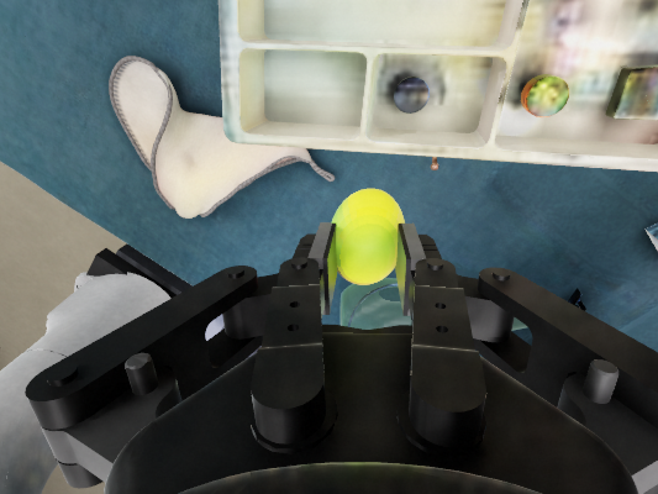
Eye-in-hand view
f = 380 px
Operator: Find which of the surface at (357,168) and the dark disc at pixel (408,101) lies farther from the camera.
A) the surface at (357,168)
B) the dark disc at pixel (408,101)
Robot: A
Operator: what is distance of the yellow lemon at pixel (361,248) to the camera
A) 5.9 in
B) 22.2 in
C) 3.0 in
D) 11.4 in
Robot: A
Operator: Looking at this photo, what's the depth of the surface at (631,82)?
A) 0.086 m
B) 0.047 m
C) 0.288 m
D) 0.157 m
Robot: D
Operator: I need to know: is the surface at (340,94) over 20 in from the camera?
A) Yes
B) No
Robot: B
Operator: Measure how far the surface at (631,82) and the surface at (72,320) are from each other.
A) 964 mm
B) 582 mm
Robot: B
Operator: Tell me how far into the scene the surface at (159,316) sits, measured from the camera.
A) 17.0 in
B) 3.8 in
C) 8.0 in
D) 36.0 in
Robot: B
